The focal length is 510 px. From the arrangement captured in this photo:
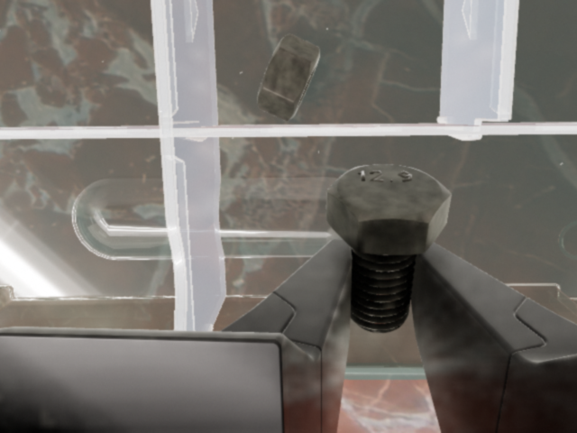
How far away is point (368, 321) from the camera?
108mm

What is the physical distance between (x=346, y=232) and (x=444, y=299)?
0.022 metres

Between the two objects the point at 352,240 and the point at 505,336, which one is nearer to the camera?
the point at 505,336

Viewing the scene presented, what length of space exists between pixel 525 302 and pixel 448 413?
24 mm

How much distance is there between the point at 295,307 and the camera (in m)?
0.075

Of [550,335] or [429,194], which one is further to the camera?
[429,194]

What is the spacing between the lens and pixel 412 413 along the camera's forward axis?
18.5 centimetres

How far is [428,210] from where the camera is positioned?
0.091m

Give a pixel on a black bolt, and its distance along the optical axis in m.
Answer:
(391, 217), 0.089 m

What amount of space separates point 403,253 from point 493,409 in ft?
0.108

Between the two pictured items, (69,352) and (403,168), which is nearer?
(69,352)

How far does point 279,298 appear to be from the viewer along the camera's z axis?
7.9 cm

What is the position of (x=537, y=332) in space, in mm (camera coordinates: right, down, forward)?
(33, 15, 66)

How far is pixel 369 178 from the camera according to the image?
0.101 m

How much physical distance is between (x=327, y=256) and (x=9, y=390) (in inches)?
2.48

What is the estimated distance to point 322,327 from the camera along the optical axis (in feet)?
0.224

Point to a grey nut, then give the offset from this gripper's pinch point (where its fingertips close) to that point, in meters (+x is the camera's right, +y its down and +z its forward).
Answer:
(295, 66), offset (-0.017, -0.051, 0.027)

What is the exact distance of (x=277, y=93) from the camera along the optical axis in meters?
0.143

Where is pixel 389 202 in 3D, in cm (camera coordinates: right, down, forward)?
(1.9, -0.3, 9.3)
